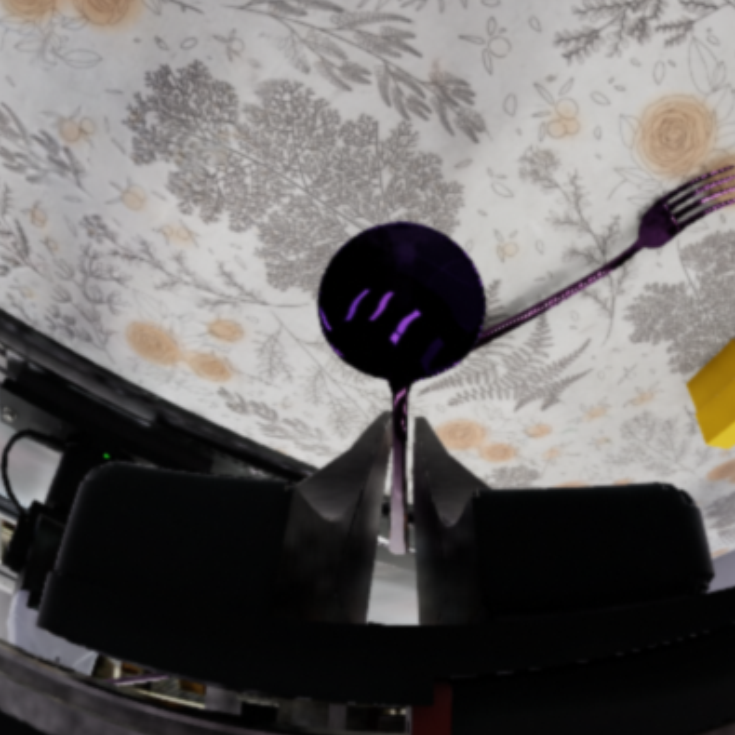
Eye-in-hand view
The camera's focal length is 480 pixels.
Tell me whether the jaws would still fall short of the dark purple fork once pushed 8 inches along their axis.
No.
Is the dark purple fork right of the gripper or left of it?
Right.
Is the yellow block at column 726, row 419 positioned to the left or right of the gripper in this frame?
Right.
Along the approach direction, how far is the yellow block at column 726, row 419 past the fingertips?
Approx. 2.2 inches.
